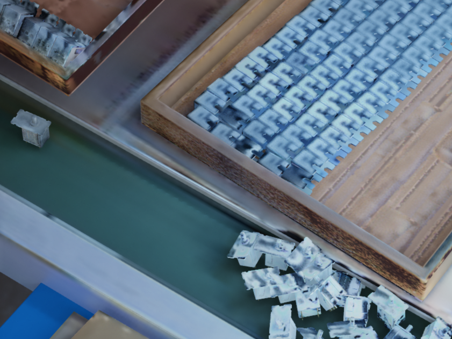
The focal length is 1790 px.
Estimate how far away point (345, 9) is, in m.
2.190
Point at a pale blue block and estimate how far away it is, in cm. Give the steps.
Location: (280, 290)
Opposite edges: (269, 292), (305, 283)
Span in the image = √((305 − 269)² + (292 − 283)²) = 37 px
Actual span ≈ 4.2 cm
Depth = focal length × actual span ÷ span in the image = 1790 × 4.2 ÷ 37 = 203.2 cm
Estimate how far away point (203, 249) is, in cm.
204.5
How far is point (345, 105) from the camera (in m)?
2.103
